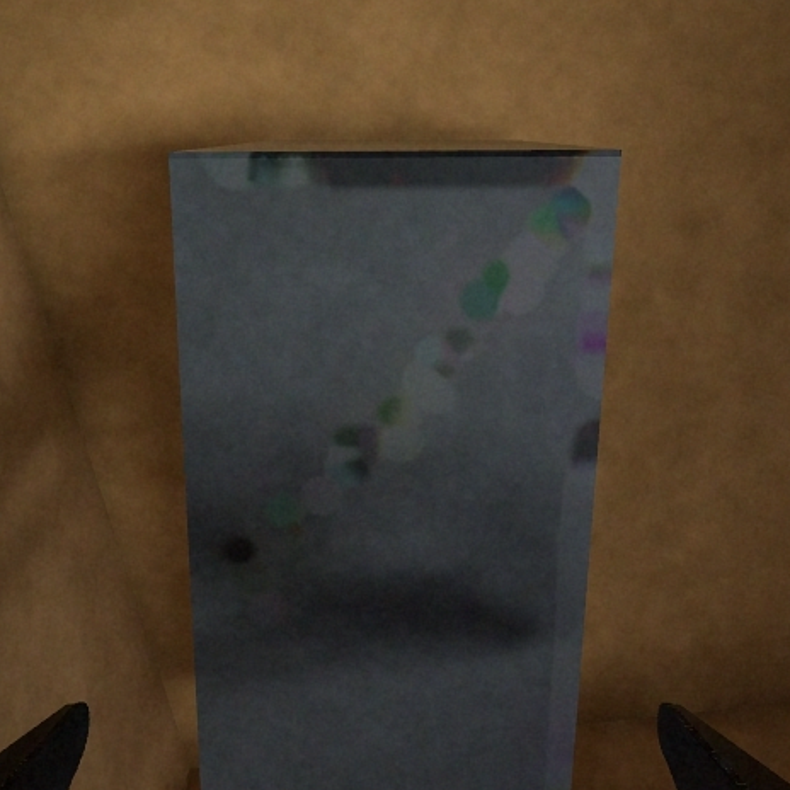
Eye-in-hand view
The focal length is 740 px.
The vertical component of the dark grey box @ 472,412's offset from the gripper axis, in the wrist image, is 4.3 cm up.
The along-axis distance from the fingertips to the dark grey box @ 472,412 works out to 1.0 cm.
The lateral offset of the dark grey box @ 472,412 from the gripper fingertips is 1.7 cm to the right.
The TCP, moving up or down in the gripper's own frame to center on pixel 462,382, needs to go 4.9 cm up.
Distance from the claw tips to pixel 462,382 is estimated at 5.2 cm.
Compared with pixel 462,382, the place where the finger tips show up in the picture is lower.
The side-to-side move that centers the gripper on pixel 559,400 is 3.1 cm to the right.
